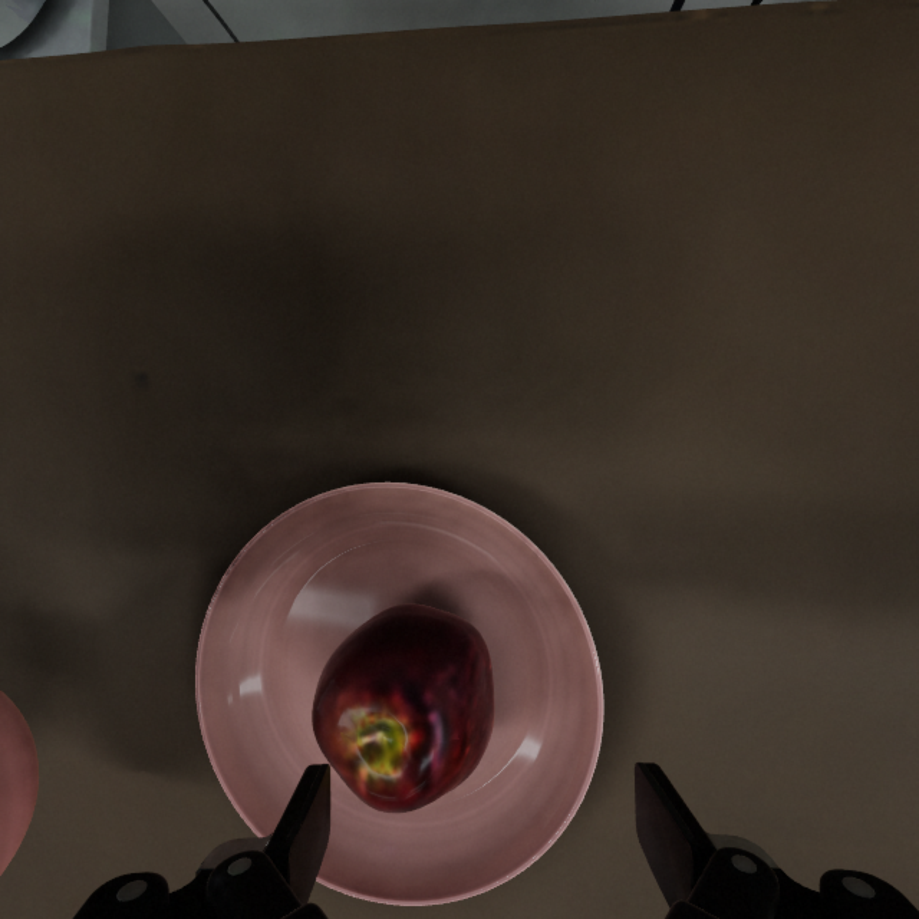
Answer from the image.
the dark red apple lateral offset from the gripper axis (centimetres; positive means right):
-3
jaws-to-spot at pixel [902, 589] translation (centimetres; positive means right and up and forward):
20, 4, 8
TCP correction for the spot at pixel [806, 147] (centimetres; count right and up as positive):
16, 25
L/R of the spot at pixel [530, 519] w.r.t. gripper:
right
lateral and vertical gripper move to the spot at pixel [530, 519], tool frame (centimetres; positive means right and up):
3, 7
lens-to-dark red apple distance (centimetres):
19
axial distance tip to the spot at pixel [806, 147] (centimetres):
8
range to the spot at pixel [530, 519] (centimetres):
27
